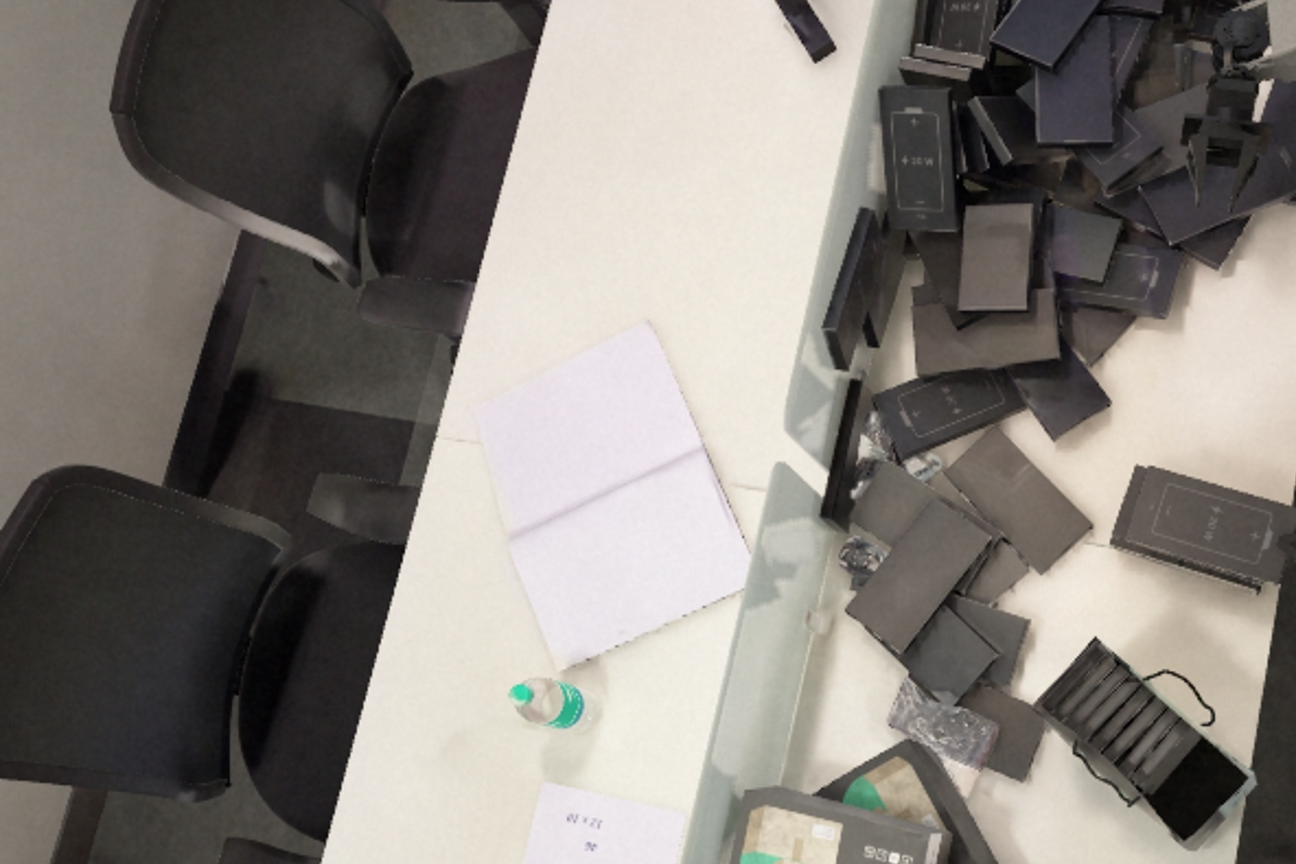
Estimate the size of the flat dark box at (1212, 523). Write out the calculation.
True size ≈ 17.0 cm
Opposite edges: (1136, 501), (1276, 543)
Apparent size = √((1276 - 1136)² + (543 - 501)²) = 146 px
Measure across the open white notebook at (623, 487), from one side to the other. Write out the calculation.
True size ≈ 31.1 cm
Opposite edges: (507, 538), (707, 451)
Apparent size = √((707 - 507)² + (538 - 451)²) = 218 px
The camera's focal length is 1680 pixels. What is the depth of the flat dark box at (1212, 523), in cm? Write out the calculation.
Distance from the camera = focal length × true size / apparent size = 1680 × 17.0 / 146 = 195.6 cm
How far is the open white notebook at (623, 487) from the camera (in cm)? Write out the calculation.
Distance from the camera = focal length × true size / apparent size = 1680 × 31.1 / 218 = 239.7 cm
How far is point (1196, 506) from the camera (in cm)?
201.4
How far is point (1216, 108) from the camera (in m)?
1.98
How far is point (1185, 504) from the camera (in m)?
2.02
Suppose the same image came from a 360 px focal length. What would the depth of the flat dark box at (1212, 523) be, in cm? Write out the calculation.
Distance from the camera = focal length × true size / apparent size = 360 × 17.0 / 146 = 41.9 cm
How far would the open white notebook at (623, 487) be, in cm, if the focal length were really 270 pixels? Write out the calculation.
Distance from the camera = focal length × true size / apparent size = 270 × 31.1 / 218 = 38.5 cm
